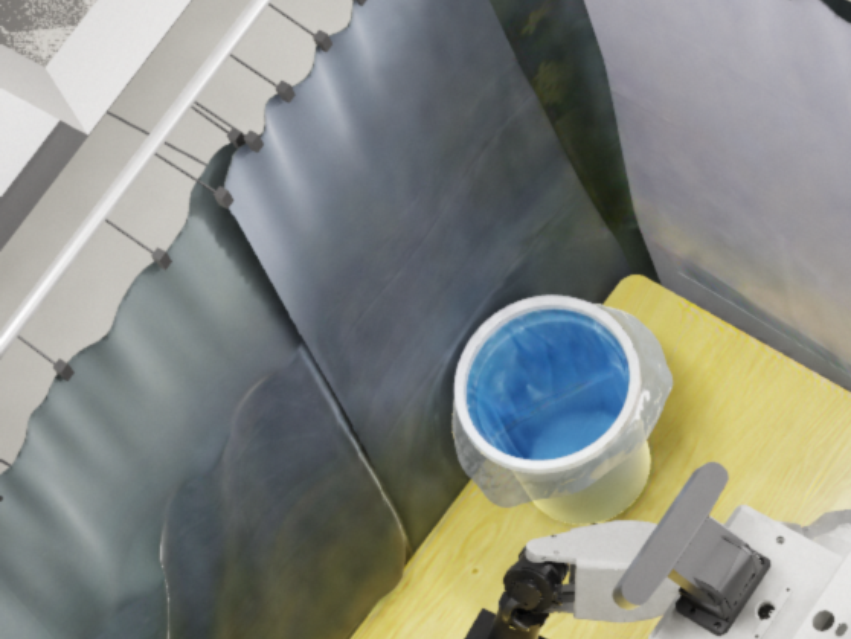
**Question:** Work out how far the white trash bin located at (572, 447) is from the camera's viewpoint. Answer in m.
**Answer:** That's 4.60 m.

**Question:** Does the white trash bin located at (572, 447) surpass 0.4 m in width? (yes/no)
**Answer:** No.

